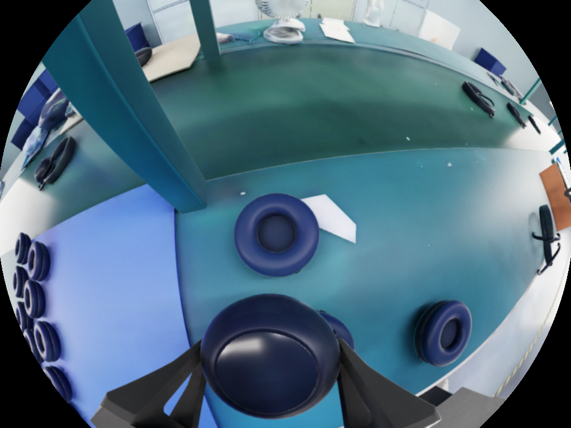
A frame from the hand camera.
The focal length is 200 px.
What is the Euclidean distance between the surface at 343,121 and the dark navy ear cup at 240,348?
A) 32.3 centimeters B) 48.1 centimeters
A
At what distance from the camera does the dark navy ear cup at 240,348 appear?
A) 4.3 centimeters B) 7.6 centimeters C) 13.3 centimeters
B
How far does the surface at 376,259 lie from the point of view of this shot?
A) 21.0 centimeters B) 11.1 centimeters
A
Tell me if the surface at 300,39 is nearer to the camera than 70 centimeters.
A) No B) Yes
B
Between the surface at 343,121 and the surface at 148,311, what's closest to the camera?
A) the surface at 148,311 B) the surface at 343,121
A
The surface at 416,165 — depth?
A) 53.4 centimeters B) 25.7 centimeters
B
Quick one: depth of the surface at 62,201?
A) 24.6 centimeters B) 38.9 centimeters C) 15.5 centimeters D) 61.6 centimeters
A
